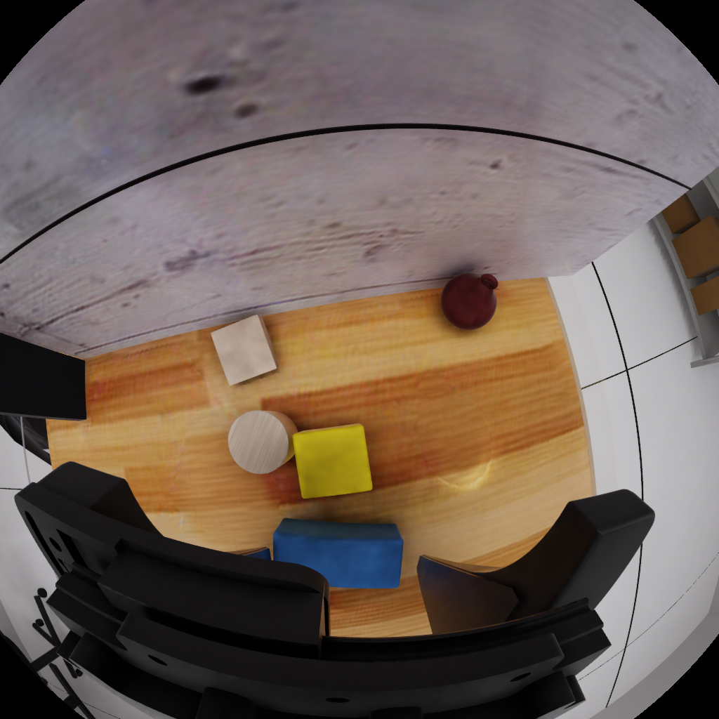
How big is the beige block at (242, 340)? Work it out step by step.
True size ≈ 3.1 cm
Endpoints: (235, 322), (255, 376)
Size in pixels = √((255 - 235)² + (376 - 322)²) = 58 px
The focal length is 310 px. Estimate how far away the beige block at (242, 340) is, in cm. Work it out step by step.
Depth = focal length × true size / size in pixels = 310 × 3.1 / 58 = 16.6 cm
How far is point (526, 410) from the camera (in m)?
0.17
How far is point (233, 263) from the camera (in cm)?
11.3
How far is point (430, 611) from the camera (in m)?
0.10
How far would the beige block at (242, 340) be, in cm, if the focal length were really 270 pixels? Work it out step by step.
Depth = focal length × true size / size in pixels = 270 × 3.1 / 58 = 14.4 cm
